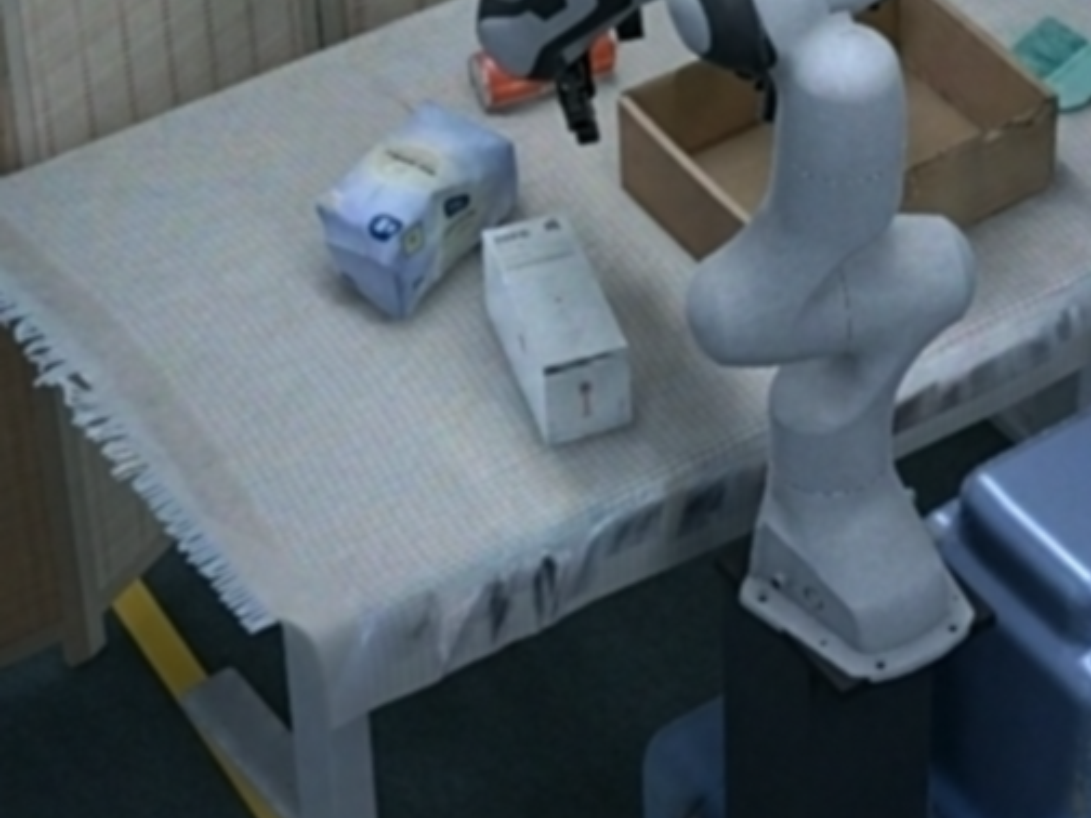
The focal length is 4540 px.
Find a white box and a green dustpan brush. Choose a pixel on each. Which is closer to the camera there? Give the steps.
White box: at (583, 390), depth ≈ 424.9 cm
Green dustpan brush: at (1083, 68), depth ≈ 470.1 cm
Compare the depths: 424.9 < 470.1
Closer: white box
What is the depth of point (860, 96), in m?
3.712
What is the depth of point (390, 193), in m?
4.389
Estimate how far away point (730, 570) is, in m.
4.132
